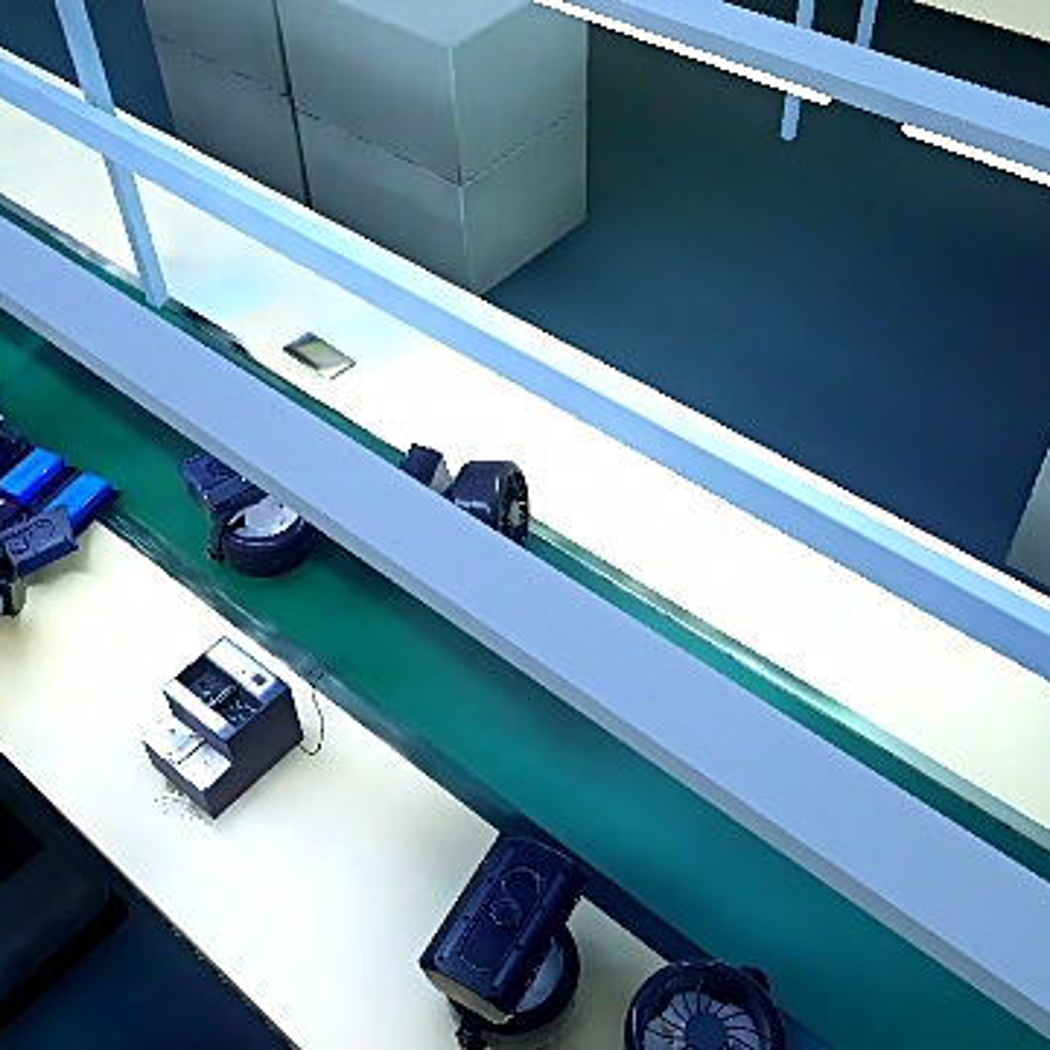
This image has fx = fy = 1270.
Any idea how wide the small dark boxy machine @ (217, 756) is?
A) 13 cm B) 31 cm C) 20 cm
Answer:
C)
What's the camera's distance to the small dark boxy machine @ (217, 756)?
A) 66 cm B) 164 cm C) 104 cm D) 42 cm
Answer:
B)
